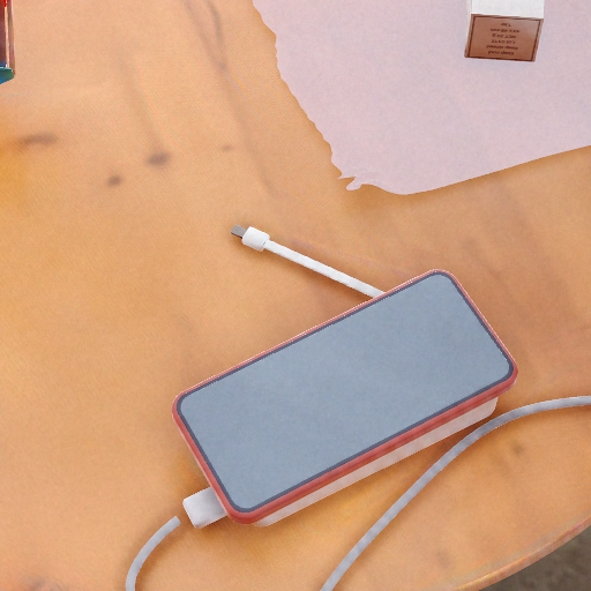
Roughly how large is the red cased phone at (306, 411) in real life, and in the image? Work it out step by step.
True size ≈ 16.8 cm
Opposite edges: (199, 467), (485, 318)
Size in pixels = sqrt((485 - 199)^2 + (467 - 318)^2) = 322 px
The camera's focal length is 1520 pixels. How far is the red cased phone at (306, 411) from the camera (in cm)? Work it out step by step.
Depth = focal length * true size / size in pixels = 1520 * 16.8 / 322 = 79.3 cm
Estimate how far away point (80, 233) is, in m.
0.864
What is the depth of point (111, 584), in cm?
75.9
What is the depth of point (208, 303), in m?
0.841
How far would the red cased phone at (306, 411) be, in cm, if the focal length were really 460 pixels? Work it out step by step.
Depth = focal length * true size / size in pixels = 460 * 16.8 / 322 = 24.0 cm
